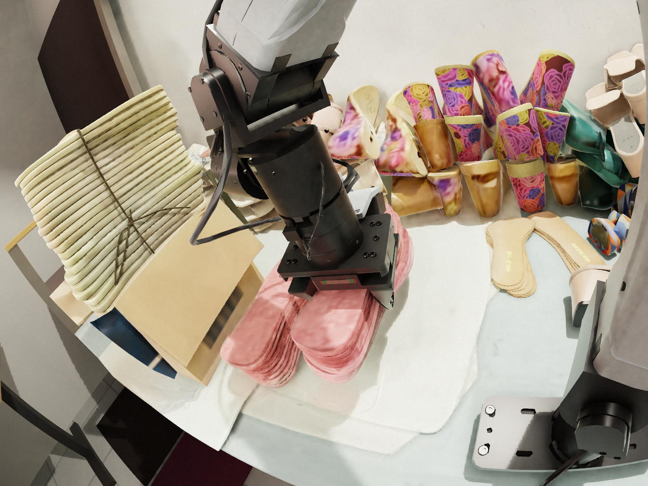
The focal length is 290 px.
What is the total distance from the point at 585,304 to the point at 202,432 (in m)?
0.466

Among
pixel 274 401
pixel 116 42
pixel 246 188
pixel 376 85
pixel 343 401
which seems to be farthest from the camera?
pixel 116 42

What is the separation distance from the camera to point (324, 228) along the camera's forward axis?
220 mm

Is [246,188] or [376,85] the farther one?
[376,85]

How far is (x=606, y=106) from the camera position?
32.6cm

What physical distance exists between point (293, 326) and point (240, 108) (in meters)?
0.185

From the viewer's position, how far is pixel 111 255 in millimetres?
282

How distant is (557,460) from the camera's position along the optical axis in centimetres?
13.7

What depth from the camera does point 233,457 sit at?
0.903 metres

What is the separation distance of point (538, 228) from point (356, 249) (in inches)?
13.80

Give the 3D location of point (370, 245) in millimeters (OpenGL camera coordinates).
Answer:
(39, -2, -244)

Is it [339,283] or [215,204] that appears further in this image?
[339,283]

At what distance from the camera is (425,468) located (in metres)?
0.202

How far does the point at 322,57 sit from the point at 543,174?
426 mm

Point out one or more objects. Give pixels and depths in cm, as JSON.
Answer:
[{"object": "pink floral wedge", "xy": [418, 98], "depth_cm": 46.0}]

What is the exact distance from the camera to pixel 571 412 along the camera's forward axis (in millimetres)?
106

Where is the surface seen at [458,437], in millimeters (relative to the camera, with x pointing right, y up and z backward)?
(128, -184, -215)

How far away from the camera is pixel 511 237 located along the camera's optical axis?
1.295 feet
